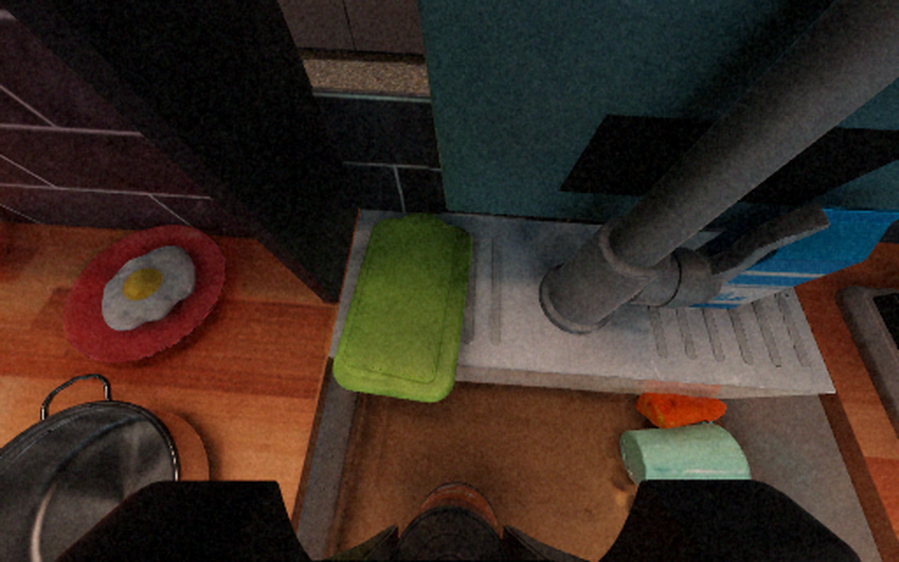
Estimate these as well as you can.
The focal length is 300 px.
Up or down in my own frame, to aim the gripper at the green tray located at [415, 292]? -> up
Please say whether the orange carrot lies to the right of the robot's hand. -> yes
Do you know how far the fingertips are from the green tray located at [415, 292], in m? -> 0.125
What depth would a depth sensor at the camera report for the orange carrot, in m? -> 0.231
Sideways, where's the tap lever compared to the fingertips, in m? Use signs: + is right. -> +0.138
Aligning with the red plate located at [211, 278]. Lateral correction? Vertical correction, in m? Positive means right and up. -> [-0.157, +0.093]
